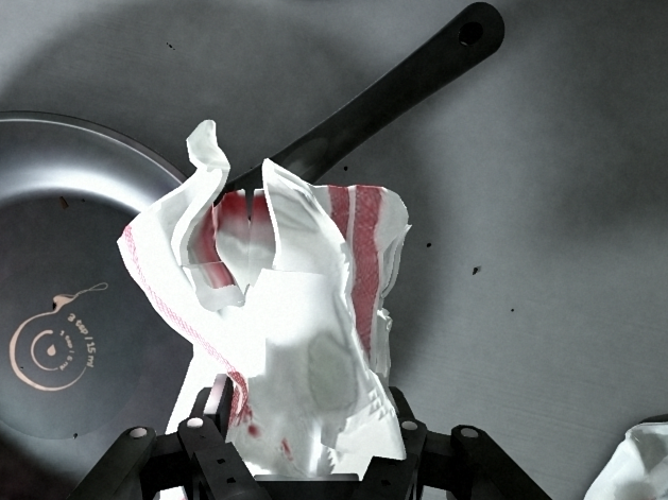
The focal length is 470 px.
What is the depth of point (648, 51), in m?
0.348
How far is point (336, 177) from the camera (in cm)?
34.9
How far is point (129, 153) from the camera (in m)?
0.303
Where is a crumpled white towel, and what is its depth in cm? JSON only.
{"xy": [277, 309], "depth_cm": 15.2}
